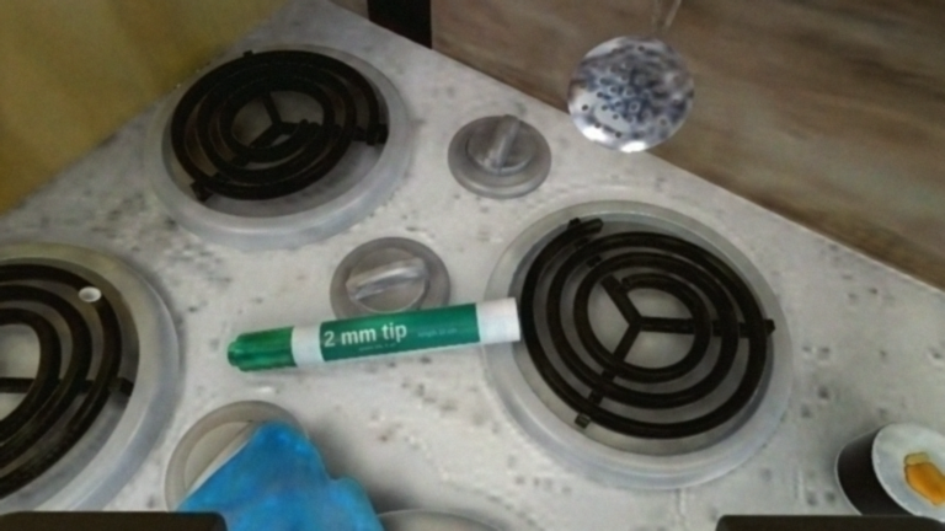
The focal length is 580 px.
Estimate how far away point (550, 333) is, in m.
0.24
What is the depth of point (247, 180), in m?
0.28
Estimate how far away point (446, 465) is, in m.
0.23
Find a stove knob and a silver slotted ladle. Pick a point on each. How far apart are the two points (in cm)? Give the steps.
Stove knob: pixel (388, 290), depth ~ 25.3 cm
Silver slotted ladle: pixel (647, 123), depth ~ 24.7 cm
Gap in the image plane ~ 13.2 cm
Depth gap = 25.3 - 24.7 = 0.6 cm
Straight-line distance = sqrt(gap in the image plane**2 + depth gap**2) = sqrt(13.2**2 + 0.6**2) = 13.2 cm
